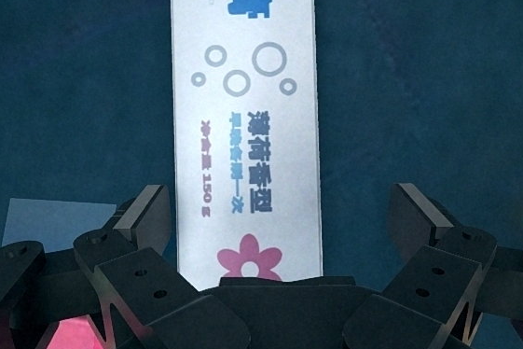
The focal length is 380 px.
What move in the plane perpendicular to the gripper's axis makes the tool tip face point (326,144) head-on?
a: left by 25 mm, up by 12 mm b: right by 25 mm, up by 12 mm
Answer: b: right by 25 mm, up by 12 mm
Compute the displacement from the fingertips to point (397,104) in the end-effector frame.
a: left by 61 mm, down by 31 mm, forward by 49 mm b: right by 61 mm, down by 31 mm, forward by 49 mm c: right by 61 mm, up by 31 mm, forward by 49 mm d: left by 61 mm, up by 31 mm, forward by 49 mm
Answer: c: right by 61 mm, up by 31 mm, forward by 49 mm
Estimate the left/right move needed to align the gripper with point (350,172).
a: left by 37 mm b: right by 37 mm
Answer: b: right by 37 mm
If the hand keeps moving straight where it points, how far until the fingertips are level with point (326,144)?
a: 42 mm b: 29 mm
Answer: a: 42 mm
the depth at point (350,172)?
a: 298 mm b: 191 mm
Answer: b: 191 mm
